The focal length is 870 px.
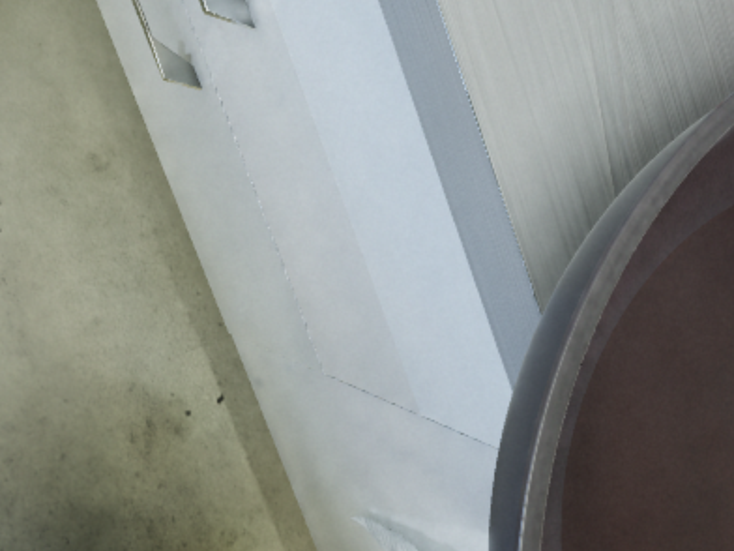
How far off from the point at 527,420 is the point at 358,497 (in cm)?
56.7

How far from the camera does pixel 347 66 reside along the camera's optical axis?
41.2cm

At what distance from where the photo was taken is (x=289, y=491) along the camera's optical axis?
3.952ft

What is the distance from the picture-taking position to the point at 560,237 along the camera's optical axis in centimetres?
26.9

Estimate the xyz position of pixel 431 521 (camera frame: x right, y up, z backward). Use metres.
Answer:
(0.044, -0.167, -0.584)

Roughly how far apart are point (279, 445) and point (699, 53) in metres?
0.837

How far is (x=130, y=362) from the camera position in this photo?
1128 millimetres

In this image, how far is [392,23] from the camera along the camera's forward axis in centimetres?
28.4

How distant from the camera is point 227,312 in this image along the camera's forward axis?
3.299ft

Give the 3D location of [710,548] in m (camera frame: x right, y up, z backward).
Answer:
(0.114, -0.091, -0.285)

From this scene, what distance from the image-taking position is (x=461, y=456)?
0.481m

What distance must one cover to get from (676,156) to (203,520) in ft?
3.475

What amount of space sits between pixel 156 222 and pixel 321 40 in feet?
2.462

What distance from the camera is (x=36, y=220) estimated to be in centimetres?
108.6

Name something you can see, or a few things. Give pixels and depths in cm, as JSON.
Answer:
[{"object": "drawer", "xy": [274, 115], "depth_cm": 55.0}]
